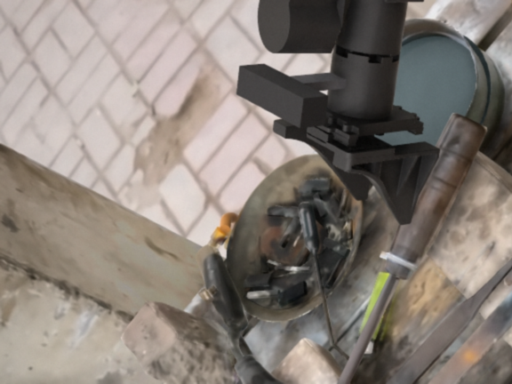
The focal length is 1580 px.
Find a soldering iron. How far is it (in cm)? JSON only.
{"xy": [408, 249], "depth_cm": 142.6}
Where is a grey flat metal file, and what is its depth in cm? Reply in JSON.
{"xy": [458, 319], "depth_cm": 139.5}
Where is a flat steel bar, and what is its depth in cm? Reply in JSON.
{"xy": [508, 312], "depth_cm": 136.3}
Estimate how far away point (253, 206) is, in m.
1.668
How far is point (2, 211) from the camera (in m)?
1.670
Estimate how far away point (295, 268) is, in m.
1.598
